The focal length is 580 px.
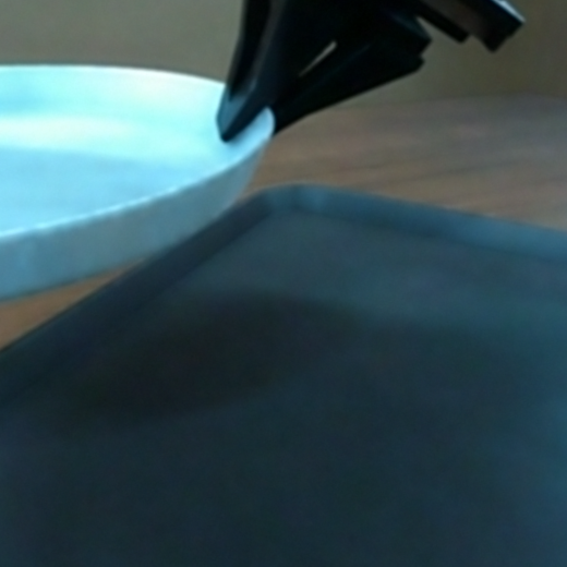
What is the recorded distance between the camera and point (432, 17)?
18.9cm

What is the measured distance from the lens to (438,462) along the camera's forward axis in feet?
0.786

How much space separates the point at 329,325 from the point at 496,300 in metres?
0.106

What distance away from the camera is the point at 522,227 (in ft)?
1.317

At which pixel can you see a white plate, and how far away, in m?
(4, 215), 0.166 m

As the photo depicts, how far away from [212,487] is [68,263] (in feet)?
0.426

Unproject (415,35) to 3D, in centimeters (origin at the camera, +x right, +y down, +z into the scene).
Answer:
(4.0, -7.5, 16.4)

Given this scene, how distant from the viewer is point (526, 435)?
25.2cm

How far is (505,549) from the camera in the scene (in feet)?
0.681

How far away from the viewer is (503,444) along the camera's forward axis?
248 millimetres

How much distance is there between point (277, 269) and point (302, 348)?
8.3 cm

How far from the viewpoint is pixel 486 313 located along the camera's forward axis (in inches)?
13.14

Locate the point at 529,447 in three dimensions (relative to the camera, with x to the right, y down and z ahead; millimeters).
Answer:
(102, 66, 246)

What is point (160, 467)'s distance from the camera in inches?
9.38
